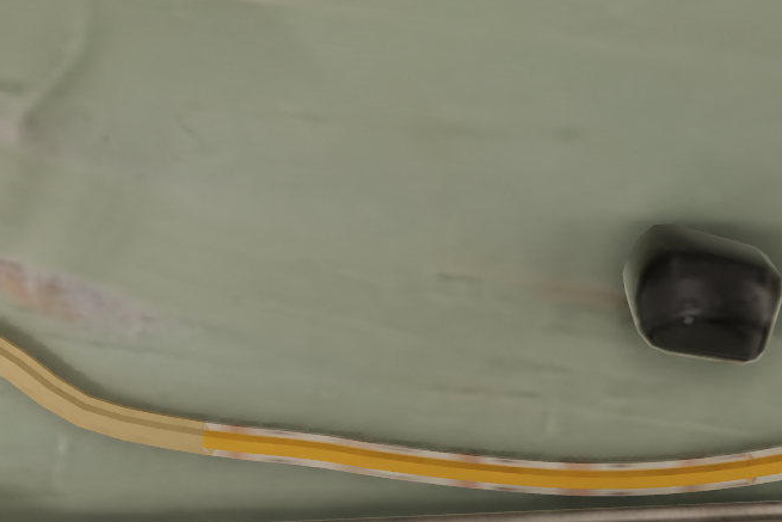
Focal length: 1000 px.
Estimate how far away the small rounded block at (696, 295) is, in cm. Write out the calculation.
Real size ≈ 2.8 cm
Opposite edges: (623, 276), (776, 317)
Size in the image = √((776 − 623)² + (317 − 276)²) = 158 px
Depth = focal length × real size ÷ size in the image = 1000 × 2.8 ÷ 158 = 17.7 cm
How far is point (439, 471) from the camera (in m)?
0.210
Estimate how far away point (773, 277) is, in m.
0.177
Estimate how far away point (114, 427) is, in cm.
21.2
